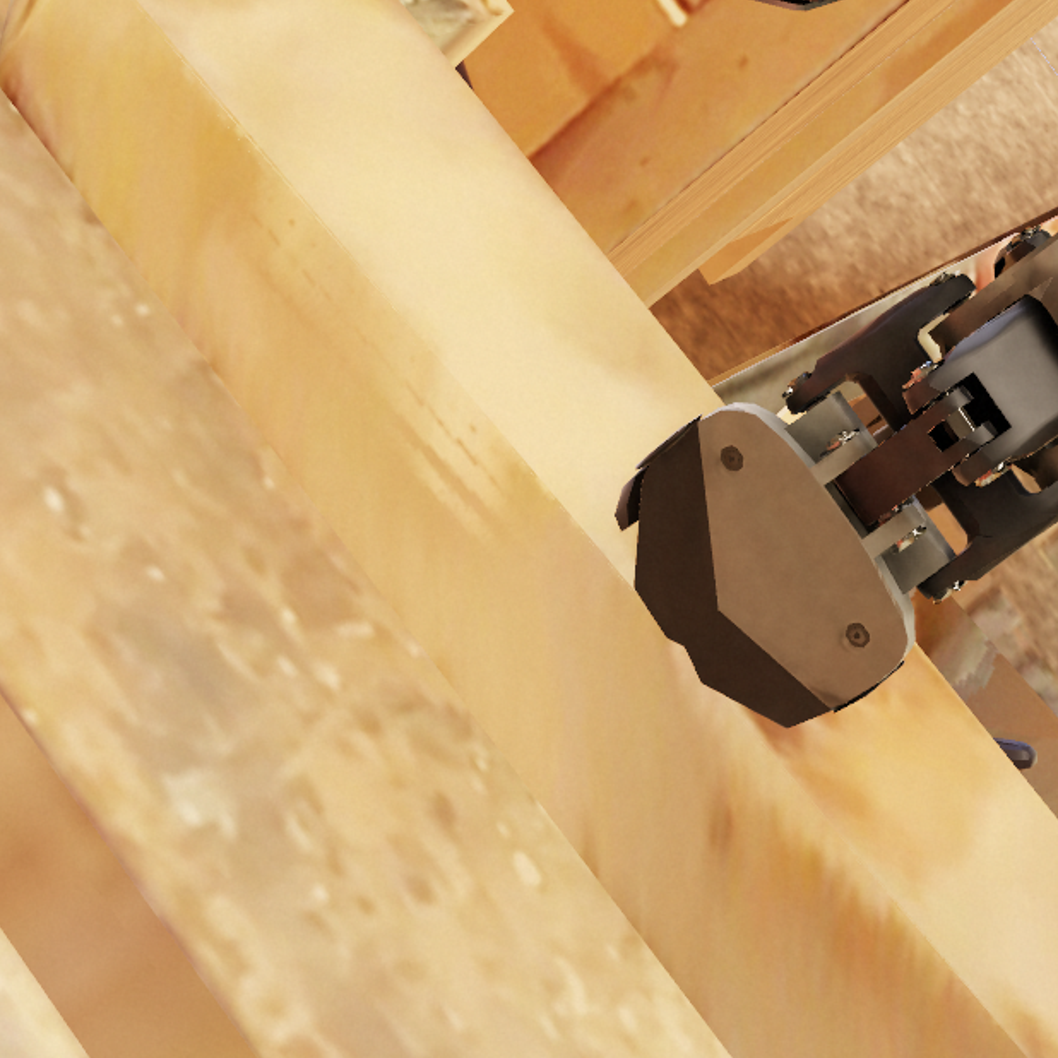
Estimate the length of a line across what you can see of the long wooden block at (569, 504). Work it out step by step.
True size ≈ 8.5 cm
Opposite edges: (411, 631), (712, 390)
Apparent size = √((712 − 411)² + (631 − 390)²) = 386 px
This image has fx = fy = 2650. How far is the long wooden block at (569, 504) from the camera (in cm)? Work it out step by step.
Depth = focal length × true size / apparent size = 2650 × 8.5 / 386 = 58.4 cm
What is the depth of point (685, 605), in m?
0.505
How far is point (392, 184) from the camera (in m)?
0.573
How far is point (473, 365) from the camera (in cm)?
55.8
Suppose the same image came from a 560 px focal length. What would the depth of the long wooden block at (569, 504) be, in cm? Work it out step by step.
Depth = focal length × true size / apparent size = 560 × 8.5 / 386 = 12.3 cm
